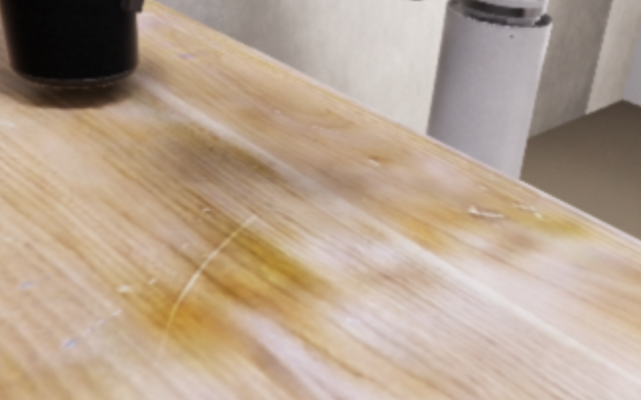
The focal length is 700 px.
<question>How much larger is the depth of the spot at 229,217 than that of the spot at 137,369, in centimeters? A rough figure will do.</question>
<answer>10 centimetres</answer>
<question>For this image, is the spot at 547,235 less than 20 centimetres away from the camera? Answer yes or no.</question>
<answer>no</answer>
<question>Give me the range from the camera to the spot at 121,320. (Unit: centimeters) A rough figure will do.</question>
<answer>31 centimetres</answer>
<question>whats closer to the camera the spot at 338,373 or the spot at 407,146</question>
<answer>the spot at 338,373</answer>
